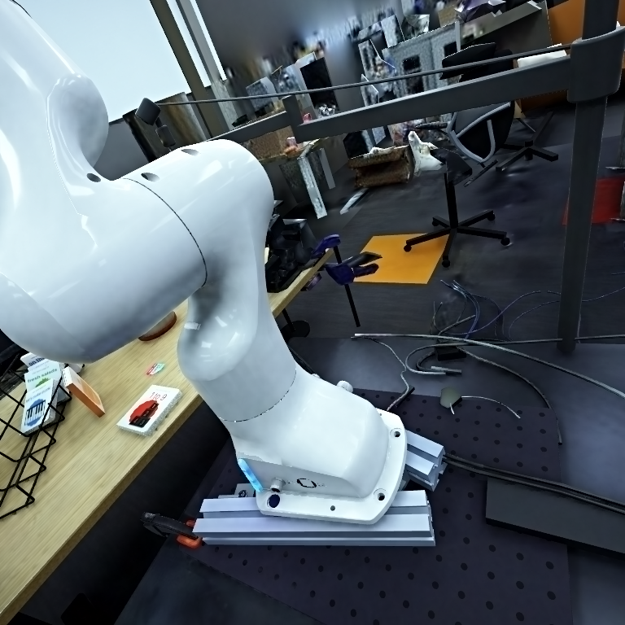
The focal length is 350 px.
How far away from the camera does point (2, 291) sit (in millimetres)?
214

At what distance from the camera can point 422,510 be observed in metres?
0.39

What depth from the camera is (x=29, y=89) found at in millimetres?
240

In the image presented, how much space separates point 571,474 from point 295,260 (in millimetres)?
701

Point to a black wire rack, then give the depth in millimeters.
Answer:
(41, 426), 682 millimeters

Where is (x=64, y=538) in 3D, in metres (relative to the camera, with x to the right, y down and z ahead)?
(-0.369, 0.337, 0.522)

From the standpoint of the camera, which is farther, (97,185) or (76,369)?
(76,369)

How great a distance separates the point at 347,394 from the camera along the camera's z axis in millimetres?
432

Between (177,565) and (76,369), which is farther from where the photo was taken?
(76,369)

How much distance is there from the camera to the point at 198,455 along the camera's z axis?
5.100ft

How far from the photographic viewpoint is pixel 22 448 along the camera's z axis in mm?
734

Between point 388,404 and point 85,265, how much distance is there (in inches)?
18.03

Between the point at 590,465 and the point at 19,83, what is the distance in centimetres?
64.4

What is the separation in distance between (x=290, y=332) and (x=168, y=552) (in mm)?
1539

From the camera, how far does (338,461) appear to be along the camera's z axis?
1.233 ft

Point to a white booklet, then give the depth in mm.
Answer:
(156, 397), 697 mm

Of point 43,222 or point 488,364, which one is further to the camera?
point 488,364

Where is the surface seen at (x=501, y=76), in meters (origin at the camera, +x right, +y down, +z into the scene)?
(0.200, -0.249, 0.370)

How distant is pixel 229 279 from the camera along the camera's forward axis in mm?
321
